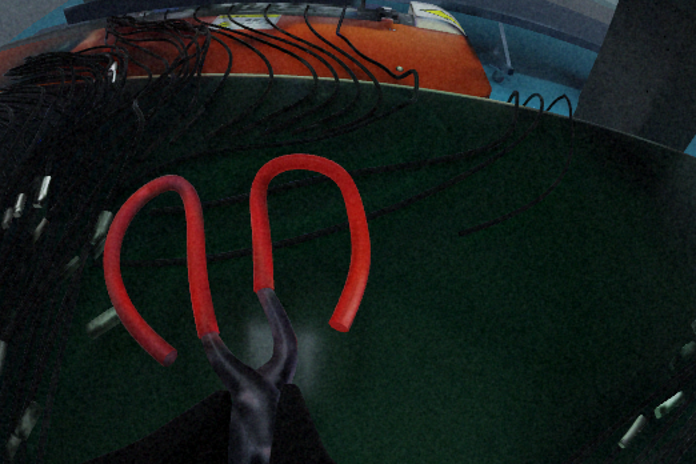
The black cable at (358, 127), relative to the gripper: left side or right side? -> Right.
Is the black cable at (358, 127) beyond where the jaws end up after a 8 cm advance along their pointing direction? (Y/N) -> Y.
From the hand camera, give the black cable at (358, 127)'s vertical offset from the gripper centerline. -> Up by 7.2 cm.
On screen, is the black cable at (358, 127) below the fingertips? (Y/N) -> N.
